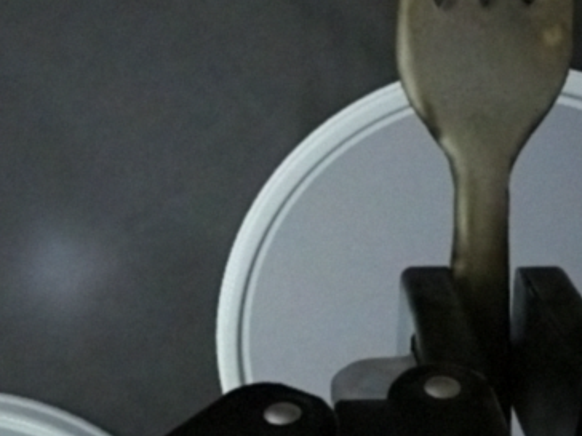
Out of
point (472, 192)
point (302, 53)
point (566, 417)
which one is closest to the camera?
point (566, 417)

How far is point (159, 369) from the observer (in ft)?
0.768

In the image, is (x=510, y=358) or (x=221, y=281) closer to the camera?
(x=510, y=358)

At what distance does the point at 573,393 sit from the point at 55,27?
0.139 metres

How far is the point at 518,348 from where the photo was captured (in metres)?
0.158

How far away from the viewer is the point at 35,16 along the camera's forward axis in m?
0.221

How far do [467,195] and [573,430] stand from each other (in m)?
0.042

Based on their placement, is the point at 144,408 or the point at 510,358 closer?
the point at 510,358

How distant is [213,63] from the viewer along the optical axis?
223 mm

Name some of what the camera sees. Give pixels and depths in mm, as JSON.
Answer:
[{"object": "fork", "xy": [466, 103], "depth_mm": 161}]

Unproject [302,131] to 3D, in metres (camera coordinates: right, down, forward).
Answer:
(0.003, -0.018, 0.225)

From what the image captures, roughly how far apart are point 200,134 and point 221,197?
0.047 feet

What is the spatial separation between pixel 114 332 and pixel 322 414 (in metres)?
0.128

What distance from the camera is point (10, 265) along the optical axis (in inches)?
9.06

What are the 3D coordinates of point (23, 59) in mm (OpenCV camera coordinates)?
(-57, -34, 223)

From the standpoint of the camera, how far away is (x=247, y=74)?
22.3 centimetres

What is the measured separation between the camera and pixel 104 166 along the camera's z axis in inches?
8.92

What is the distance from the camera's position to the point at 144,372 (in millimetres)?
234
